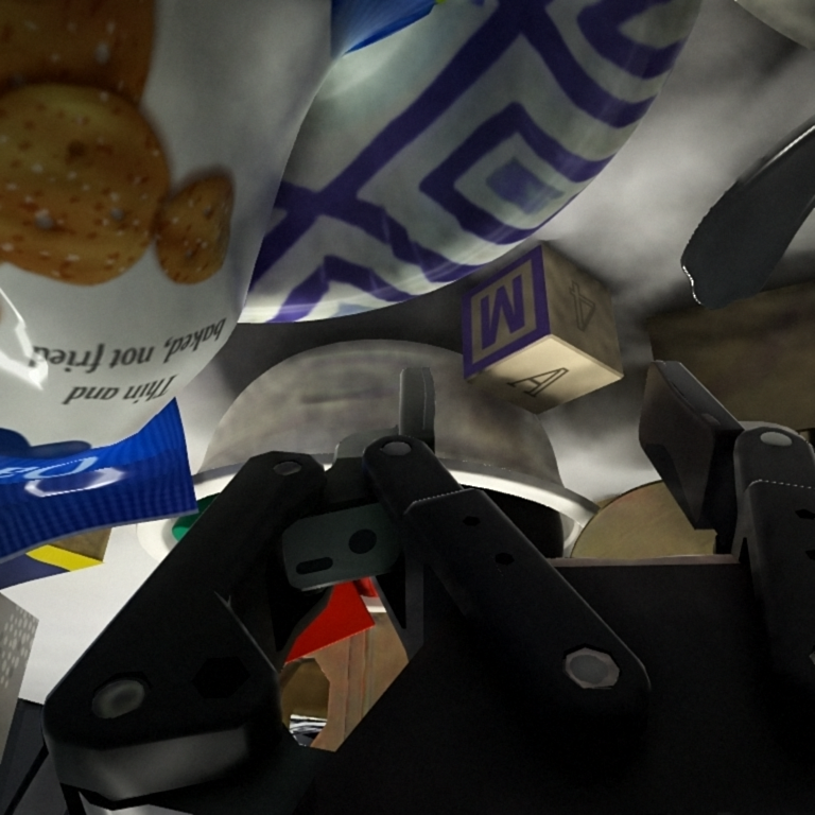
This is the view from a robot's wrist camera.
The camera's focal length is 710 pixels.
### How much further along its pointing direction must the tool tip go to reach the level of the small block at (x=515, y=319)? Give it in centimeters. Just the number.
2.3

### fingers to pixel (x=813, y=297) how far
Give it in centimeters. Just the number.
9.1

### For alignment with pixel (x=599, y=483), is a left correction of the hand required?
No

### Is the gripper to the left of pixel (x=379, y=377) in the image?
No

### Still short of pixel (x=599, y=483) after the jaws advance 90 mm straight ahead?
Yes

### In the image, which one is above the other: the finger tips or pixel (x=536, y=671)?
The finger tips

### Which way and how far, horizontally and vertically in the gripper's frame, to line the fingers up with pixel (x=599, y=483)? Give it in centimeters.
6.1 to the right, 10.6 down

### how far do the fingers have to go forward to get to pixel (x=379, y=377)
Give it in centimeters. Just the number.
3.3

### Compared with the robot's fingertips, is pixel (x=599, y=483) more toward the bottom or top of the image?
Bottom

